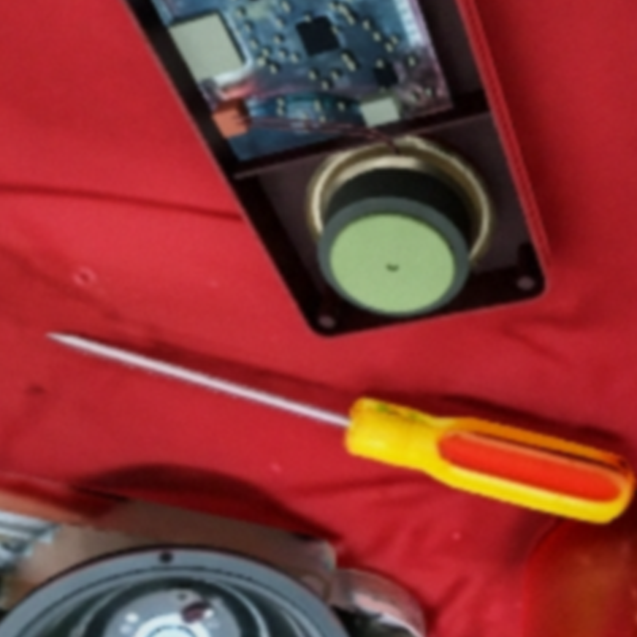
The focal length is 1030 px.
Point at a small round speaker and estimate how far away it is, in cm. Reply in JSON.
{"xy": [443, 218], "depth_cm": 24.0}
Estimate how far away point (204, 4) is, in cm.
22.0
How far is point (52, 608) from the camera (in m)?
0.342
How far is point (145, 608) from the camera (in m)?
0.390
